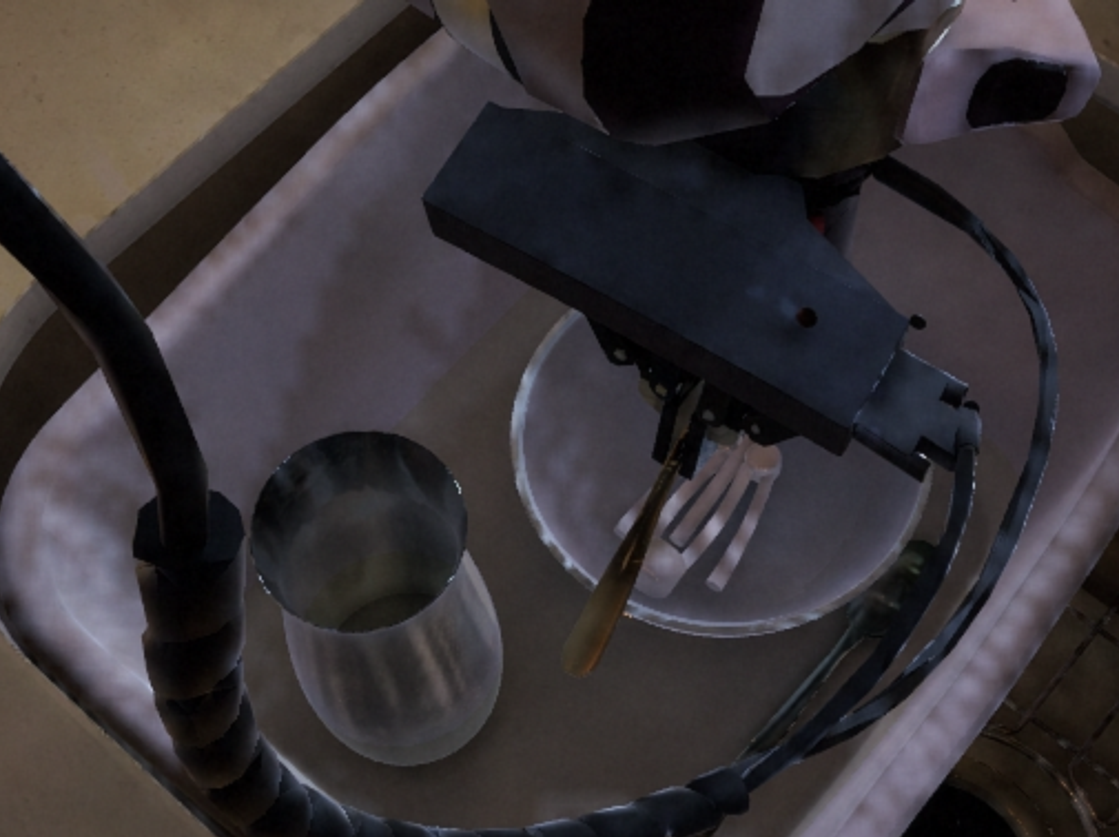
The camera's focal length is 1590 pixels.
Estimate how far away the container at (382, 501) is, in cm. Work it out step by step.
True span ≈ 7.2 cm
Edges: (283, 619), (469, 558)
Span in the image = √((469 - 283)² + (619 - 558)²) = 196 px
Distance = focal length × true span / span in the image = 1590 × 7.2 / 196 = 58.4 cm
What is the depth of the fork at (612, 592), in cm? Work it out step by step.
True span ≈ 9.2 cm
Edges: (571, 674), (680, 458)
Span in the image = √((680 - 571)² + (674 - 458)²) = 242 px
Distance = focal length × true span / span in the image = 1590 × 9.2 / 242 = 60.4 cm
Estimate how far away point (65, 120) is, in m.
0.563
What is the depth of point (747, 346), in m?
0.412
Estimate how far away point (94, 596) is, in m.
0.561
